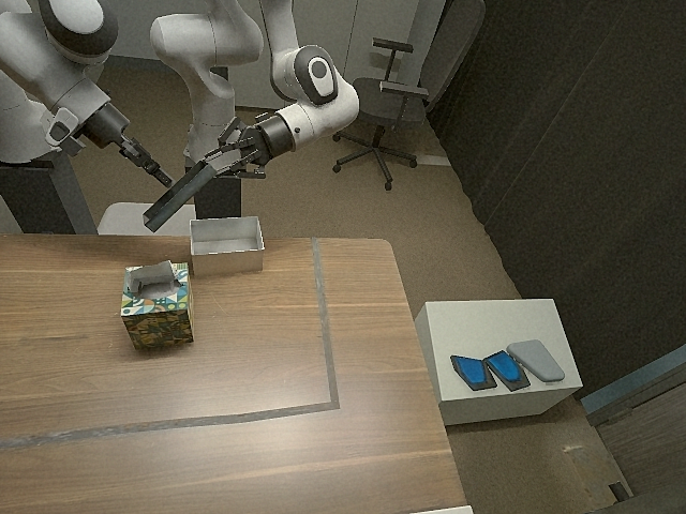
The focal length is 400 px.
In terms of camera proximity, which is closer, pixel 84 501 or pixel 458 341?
pixel 84 501

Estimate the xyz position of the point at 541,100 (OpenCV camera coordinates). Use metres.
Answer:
(1.026, -0.811, 2.071)

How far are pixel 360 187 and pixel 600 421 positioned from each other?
1.810 metres

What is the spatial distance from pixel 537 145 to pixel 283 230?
145.9 cm

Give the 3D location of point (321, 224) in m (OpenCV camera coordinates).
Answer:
(-0.130, -0.194, 2.380)

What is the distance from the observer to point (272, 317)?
2.974 ft

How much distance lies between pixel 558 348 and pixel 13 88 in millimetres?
2018

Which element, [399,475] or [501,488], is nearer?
[399,475]

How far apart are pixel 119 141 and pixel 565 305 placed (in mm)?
1961

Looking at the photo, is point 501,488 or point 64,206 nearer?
point 64,206

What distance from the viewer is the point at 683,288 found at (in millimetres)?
1423

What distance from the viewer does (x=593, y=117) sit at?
70.83 inches

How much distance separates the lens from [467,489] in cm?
156.8

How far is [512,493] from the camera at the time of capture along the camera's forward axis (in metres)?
1.591

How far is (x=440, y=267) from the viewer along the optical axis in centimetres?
233.0

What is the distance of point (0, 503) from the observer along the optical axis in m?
0.611

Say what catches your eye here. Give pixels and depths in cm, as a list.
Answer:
- tissue box [168,314]: 73.8 cm
- black box lid [184,189]: 72.9 cm
- white tissue [151,272]: 73.6 cm

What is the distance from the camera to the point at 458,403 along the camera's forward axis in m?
1.503
